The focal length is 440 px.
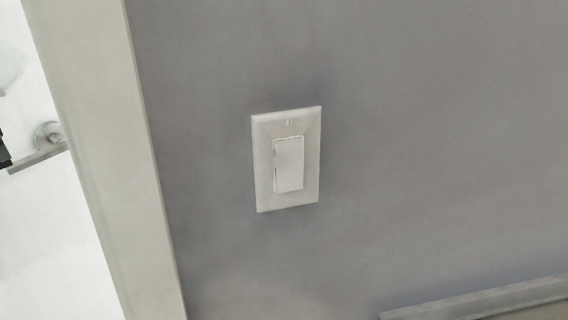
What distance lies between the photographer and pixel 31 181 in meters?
0.893

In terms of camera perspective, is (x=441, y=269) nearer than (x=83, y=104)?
No

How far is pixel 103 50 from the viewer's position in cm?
32.1

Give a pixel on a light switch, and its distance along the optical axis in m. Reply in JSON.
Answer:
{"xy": [292, 170], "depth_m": 0.460}

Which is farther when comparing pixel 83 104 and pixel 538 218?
pixel 538 218

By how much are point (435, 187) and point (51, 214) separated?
0.814 meters

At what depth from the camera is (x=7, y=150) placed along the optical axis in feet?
1.936

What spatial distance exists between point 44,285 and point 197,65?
2.862 feet

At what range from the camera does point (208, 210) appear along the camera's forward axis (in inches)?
18.44

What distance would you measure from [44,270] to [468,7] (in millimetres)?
1005

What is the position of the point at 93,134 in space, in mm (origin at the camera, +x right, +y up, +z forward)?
(-155, 21, 355)

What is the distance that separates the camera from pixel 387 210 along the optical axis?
54.3 centimetres

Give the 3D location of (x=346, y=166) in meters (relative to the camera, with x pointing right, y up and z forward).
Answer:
(0.070, -0.007, 0.488)

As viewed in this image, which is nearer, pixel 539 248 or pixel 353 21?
pixel 353 21

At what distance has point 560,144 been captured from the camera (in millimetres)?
565

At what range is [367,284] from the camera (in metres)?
0.611

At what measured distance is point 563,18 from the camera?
46.1cm

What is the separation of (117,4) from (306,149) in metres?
0.226
